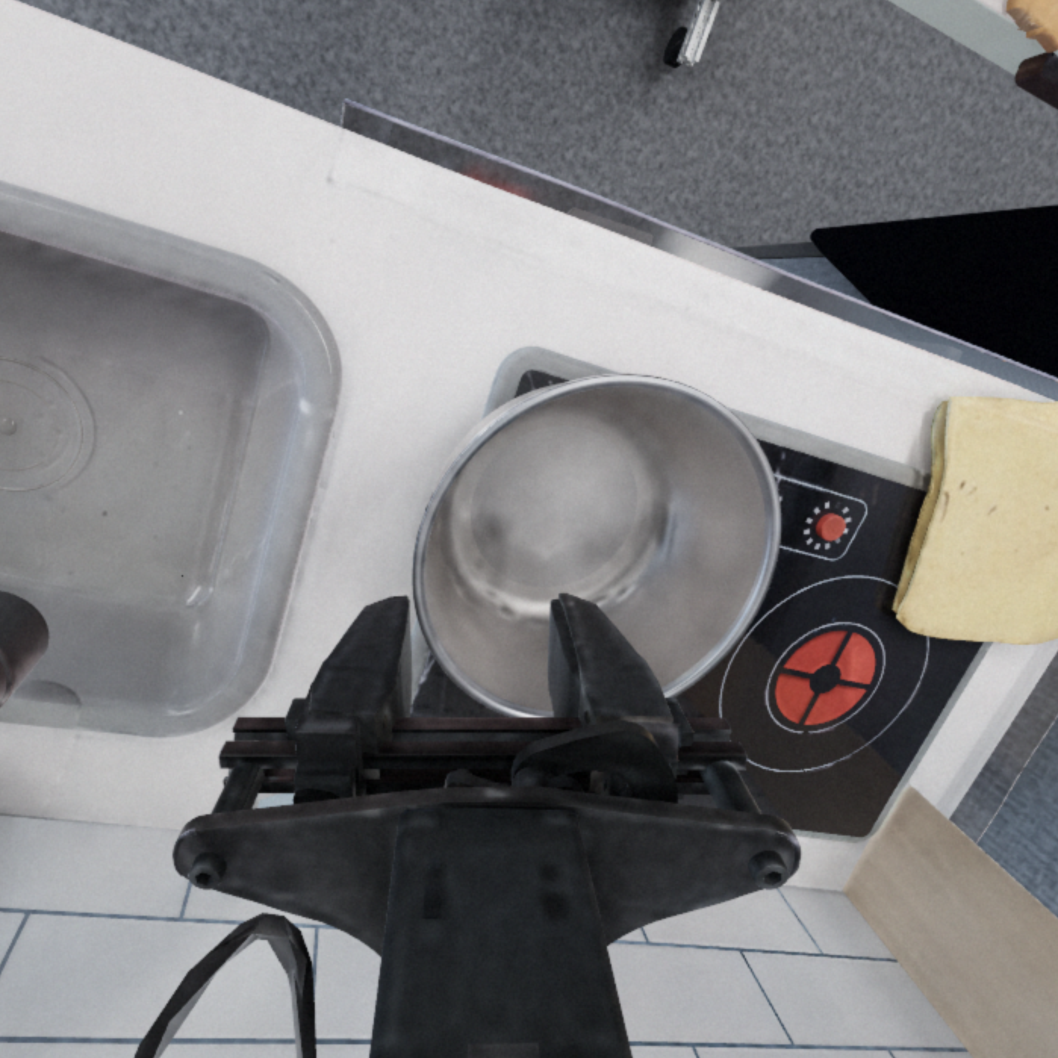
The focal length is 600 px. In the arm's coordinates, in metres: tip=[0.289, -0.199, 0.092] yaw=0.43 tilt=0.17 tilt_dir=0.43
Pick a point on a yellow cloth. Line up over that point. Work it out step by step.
Yellow cloth: at (1029, 541)
Going straight down, the gripper lands at: (442, 529)
Offset right in the image ~ 0.258 m
Offset up in the image ~ -0.022 m
Image right, in the arm's axes = (cos(yaw), sin(yaw)) = (cos(0.43), sin(0.43)) = (0.909, 0.417)
Image up, in the arm's axes = (-sin(yaw), cos(yaw)) = (-0.417, 0.909)
Move = offset right * image right + offset up * image up = 0.258 * (0.909, 0.417) + (-0.022) * (-0.417, 0.909) = (0.244, 0.088) m
New position = tip + move = (0.289, -0.199) + (0.244, 0.088) = (0.533, -0.111) m
Length of the move = sqrt(0.244**2 + 0.088**2) = 0.259 m
Lined up before the move (within 0.02 m)? 0.259 >= 0.02, so no
